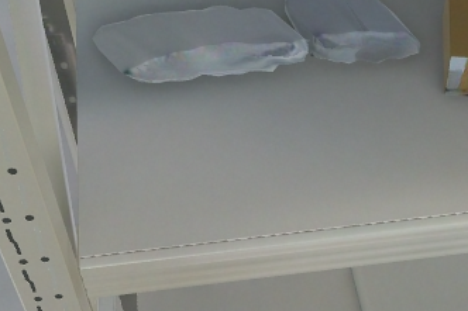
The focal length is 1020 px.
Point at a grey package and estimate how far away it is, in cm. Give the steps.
Pixel: (127, 49)
Edge pixels: (103, 53), (297, 32)
Span in pixels = sqrt((297 - 103)^2 + (53 - 32)^2) = 195 px
Real span: about 19.1 cm
Depth = focal length * real span / span in pixels = 1020 * 19.1 / 195 = 99.9 cm
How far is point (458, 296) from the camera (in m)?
1.41
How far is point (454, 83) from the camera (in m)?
0.98
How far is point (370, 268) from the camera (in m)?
1.43
